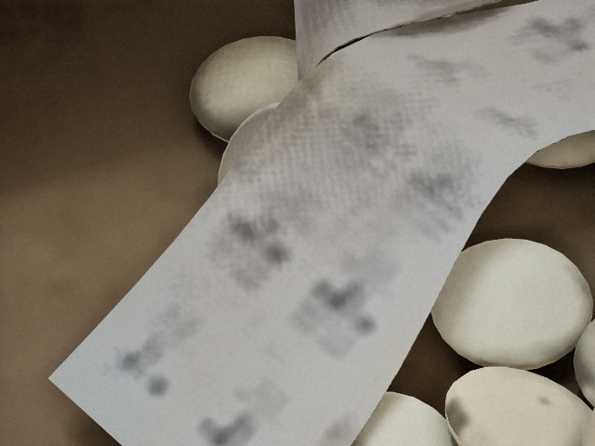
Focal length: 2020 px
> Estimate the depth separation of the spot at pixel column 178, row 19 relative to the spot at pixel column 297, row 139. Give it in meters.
0.087
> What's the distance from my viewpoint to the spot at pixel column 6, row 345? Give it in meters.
0.581
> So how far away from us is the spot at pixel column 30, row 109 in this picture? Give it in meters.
0.640
